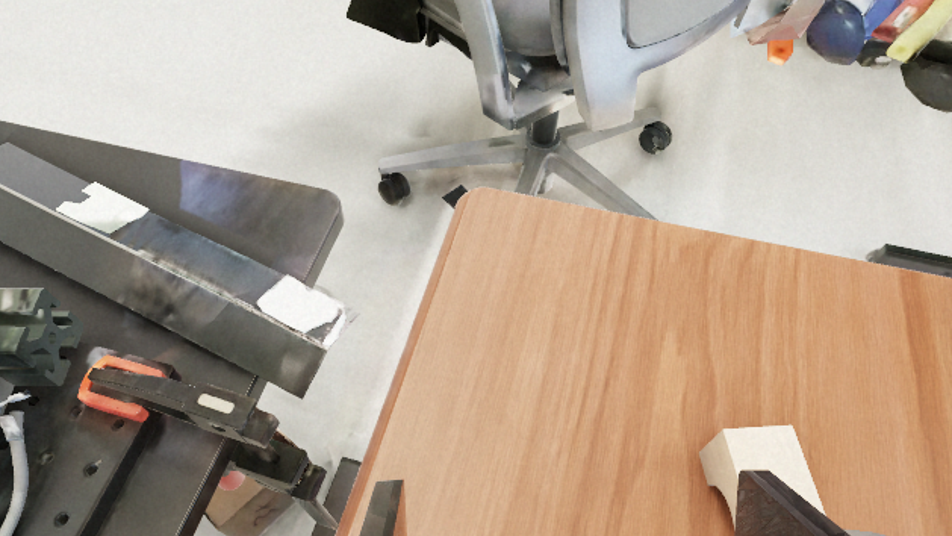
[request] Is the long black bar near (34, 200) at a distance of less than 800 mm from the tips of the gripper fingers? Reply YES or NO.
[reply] YES
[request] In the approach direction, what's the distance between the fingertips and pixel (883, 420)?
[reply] Moving straight along its axis, the tool tip reaches the level of pixel (883, 420) after 106 mm.
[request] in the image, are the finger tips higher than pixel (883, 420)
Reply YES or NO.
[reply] NO.
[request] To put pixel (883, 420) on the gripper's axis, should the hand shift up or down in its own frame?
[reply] In the end effector's frame, pointing straight at pixel (883, 420) requires the gripper to move down.
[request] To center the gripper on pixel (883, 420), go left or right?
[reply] To bring the tool in line with pixel (883, 420), nudge it right.
